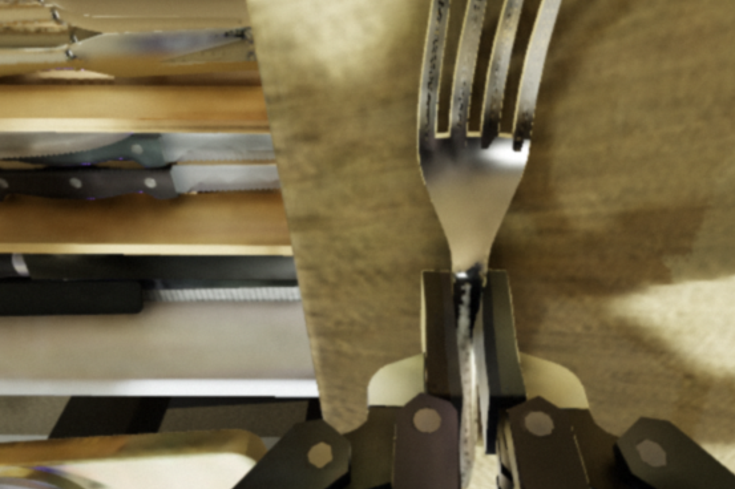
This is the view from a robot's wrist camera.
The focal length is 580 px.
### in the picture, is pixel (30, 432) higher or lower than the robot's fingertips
Lower.

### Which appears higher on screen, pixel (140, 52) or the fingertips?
Pixel (140, 52).

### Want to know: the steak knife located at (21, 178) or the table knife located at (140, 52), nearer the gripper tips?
The table knife.

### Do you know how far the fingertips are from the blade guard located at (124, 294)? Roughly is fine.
29 centimeters.

